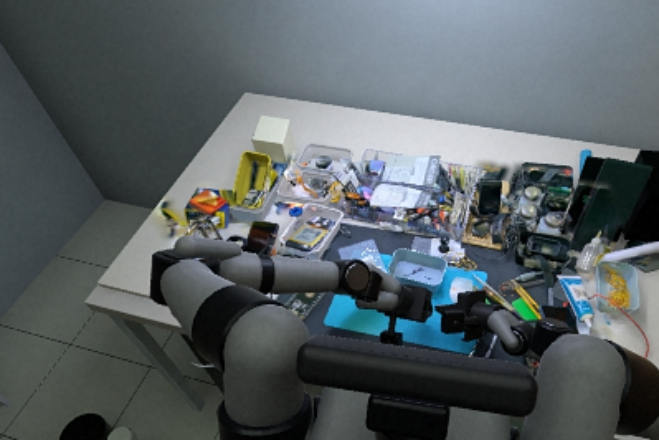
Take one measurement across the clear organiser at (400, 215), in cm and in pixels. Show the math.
Physical size ≈ 34.4 cm
Edges: (340, 191), (467, 217)
Size in the image = sqrt((467 - 340)^2 + (217 - 191)^2) = 130 px
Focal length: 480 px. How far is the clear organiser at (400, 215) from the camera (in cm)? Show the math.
Distance = focal length * physical size / size in the image = 480 * 34.4 / 130 = 127.0 cm
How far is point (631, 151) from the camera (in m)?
1.447
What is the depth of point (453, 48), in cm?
138.2
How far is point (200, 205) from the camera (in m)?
1.267
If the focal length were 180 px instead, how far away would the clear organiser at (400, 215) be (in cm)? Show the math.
Distance = focal length * physical size / size in the image = 180 * 34.4 / 130 = 47.6 cm
